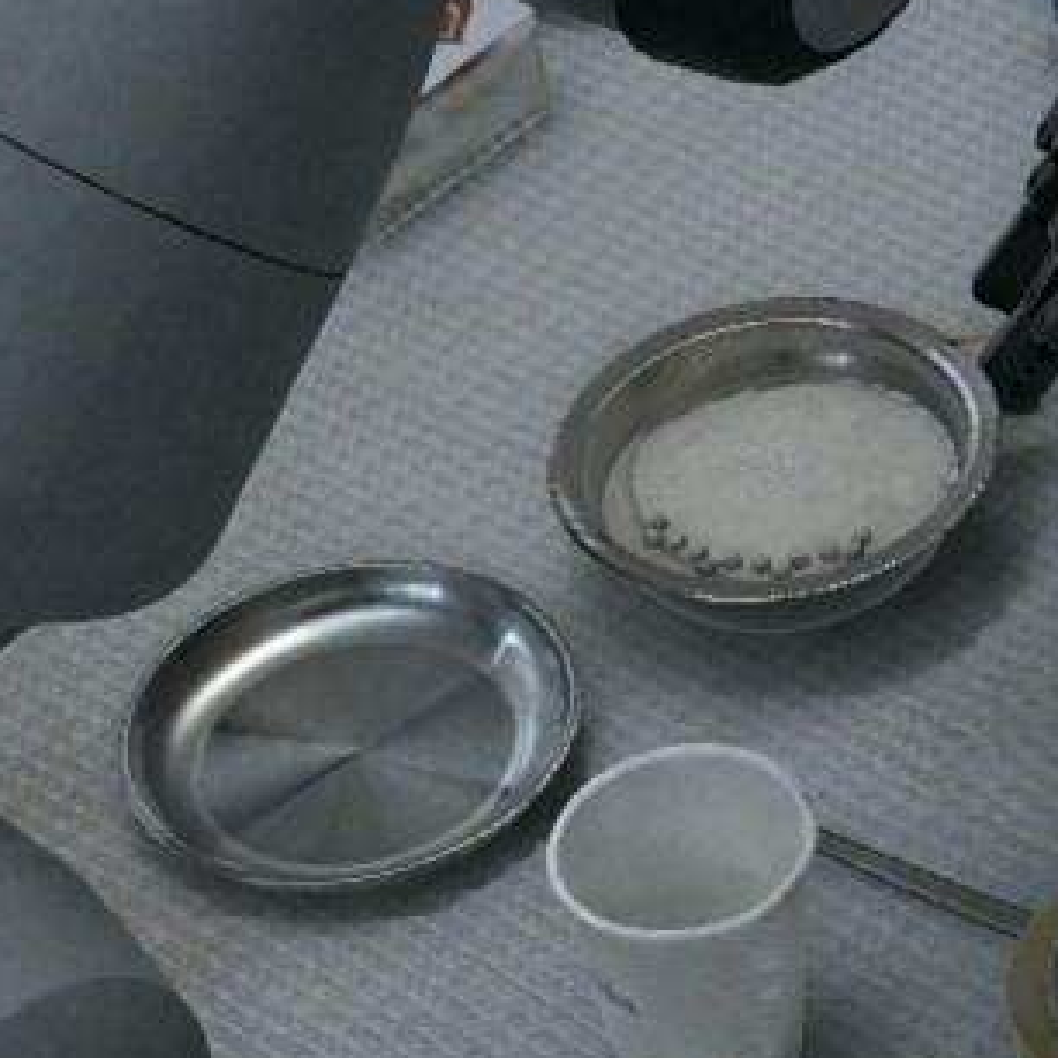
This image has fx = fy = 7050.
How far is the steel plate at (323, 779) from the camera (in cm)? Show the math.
Physical size ~ 14.1 cm
Edges: (121, 783), (580, 668)
Size in pixels = sqrt((580 - 121)**2 + (783 - 668)**2) = 473 px
Distance from the camera = focal length * physical size / size in pixels = 7050 * 14.1 / 473 = 210.2 cm
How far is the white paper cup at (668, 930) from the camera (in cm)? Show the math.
Physical size ~ 6.4 cm
Edges: (573, 930), (805, 930)
Size in pixels = 805 - 573 = 232 px
Distance from the camera = focal length * physical size / size in pixels = 7050 * 6.4 / 232 = 194.5 cm
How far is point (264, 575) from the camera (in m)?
2.180
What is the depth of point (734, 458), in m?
2.153
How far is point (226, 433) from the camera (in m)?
1.538
